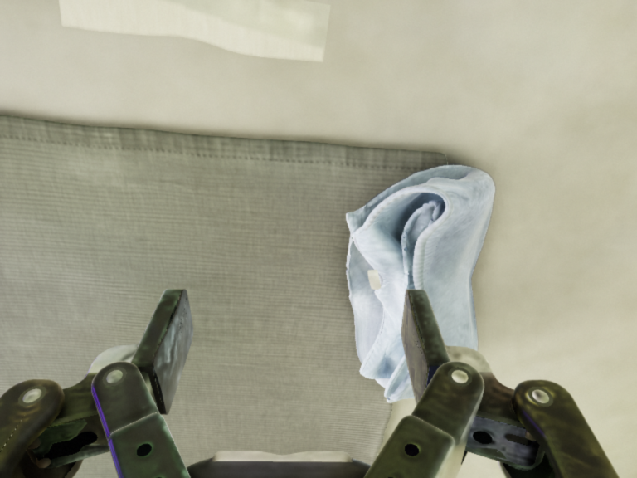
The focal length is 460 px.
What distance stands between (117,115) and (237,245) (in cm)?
9.9

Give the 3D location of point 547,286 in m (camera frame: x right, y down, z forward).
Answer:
(0.153, 0.032, 0.308)

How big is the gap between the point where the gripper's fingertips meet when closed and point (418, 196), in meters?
0.091

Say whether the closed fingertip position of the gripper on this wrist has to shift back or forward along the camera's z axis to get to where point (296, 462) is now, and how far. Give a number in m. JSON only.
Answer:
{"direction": "back", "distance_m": 0.072}

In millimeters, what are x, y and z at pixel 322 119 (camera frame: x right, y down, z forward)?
(2, -64, 247)

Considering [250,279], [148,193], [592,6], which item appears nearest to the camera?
[592,6]

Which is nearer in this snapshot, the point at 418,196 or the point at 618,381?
the point at 418,196

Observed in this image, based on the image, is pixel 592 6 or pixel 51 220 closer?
pixel 592 6

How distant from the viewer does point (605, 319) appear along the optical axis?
32.4cm

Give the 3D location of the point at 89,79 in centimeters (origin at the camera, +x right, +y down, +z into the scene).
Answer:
(-11.7, -8.2, 23.6)

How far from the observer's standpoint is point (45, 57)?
230mm

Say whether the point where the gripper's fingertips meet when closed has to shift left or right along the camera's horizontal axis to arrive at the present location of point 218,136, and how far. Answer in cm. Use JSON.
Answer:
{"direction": "left", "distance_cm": 4.6}

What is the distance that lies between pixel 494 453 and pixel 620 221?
0.222 metres

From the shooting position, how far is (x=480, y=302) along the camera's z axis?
316 mm

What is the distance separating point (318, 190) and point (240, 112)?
6.1 cm

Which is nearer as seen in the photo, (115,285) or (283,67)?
(283,67)

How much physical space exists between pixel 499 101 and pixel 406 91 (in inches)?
1.95

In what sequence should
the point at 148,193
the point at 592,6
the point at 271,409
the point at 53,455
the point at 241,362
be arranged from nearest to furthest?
the point at 53,455, the point at 592,6, the point at 148,193, the point at 241,362, the point at 271,409

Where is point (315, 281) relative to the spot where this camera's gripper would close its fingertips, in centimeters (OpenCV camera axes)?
(0.6, 0.7, 12.8)

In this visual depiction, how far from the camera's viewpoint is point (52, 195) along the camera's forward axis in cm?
26.8

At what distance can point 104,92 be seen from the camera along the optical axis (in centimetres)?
23.9

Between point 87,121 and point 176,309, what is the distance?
153mm

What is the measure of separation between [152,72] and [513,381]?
12.99 inches

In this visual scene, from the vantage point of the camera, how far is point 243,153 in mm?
254

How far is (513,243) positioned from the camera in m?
0.290

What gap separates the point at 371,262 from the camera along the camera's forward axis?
239 millimetres

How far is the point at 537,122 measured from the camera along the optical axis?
0.813 ft
